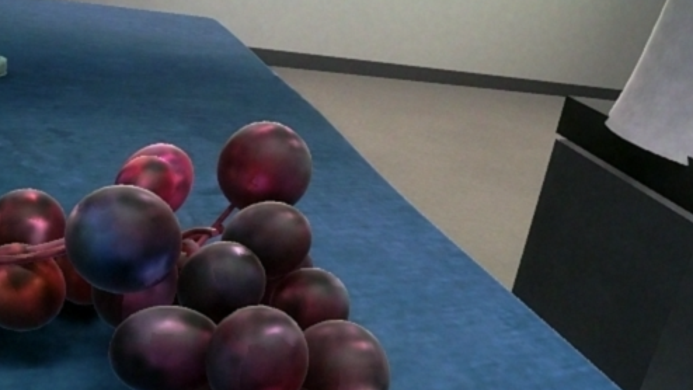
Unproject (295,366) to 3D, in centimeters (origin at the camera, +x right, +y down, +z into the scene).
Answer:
(-0.9, 3.1, 12.6)

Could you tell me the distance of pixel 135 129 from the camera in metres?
0.330

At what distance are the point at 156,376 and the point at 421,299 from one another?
0.374ft

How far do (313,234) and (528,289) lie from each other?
27.9cm

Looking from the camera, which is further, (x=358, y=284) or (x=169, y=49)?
(x=169, y=49)

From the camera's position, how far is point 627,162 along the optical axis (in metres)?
0.412

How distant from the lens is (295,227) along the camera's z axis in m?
0.147

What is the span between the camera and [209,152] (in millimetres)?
319

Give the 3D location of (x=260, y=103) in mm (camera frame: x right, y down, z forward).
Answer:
(-50, -54, 411)

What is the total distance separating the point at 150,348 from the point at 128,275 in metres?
0.016

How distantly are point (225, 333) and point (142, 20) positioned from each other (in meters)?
0.508

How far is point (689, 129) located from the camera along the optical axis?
0.368 meters

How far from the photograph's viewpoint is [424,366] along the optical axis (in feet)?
0.622

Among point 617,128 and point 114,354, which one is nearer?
point 114,354

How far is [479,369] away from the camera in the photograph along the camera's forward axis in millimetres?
192

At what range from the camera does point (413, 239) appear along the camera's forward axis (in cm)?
26.7

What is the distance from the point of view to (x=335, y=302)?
0.496ft

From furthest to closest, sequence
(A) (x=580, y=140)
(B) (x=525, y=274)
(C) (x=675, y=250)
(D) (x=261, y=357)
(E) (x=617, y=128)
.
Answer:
(B) (x=525, y=274), (A) (x=580, y=140), (E) (x=617, y=128), (C) (x=675, y=250), (D) (x=261, y=357)

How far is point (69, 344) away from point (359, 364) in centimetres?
8.1

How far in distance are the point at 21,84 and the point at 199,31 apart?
0.236 metres

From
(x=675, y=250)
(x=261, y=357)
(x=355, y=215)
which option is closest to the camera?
(x=261, y=357)

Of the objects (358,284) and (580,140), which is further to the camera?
(580,140)

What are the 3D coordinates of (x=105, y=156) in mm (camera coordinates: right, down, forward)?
(-99, -16, 294)
